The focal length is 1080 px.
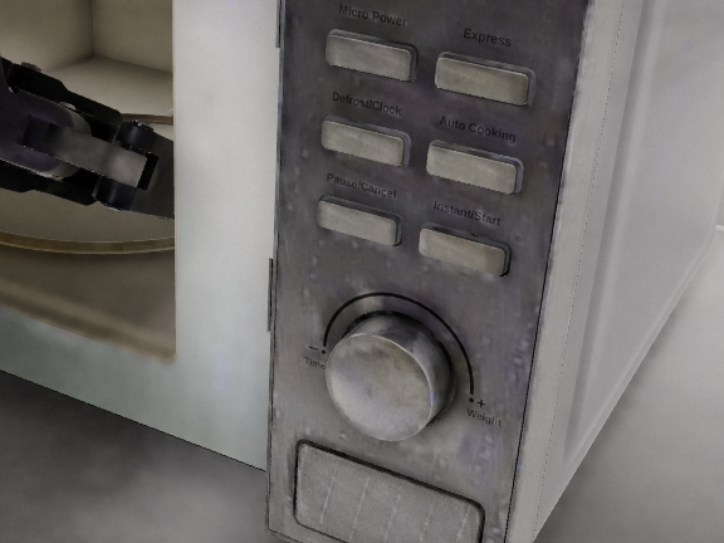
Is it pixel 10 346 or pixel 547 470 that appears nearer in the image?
pixel 547 470

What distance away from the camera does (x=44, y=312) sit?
0.393 m

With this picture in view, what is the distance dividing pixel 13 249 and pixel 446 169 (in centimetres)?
25.2

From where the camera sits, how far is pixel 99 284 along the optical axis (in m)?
0.429

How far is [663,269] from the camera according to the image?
40.7 centimetres

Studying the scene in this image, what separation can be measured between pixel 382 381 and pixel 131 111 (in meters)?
0.388

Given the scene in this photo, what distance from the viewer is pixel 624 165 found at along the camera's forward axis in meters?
0.296

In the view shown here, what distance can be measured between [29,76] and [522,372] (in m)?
0.188

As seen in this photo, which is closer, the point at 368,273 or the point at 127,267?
the point at 368,273

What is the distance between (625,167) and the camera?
0.298 metres

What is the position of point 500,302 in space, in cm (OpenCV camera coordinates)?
(3.5, 0.8, 26.9)

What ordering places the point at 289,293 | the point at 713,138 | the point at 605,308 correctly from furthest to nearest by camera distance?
the point at 713,138 > the point at 605,308 > the point at 289,293

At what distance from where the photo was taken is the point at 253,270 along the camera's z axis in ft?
1.102

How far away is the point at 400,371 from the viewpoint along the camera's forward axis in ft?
0.907

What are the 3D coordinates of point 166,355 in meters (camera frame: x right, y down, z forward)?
(-0.066, 0.028, 0.372)

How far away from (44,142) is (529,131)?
0.531ft

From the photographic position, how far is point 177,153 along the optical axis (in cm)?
33.3

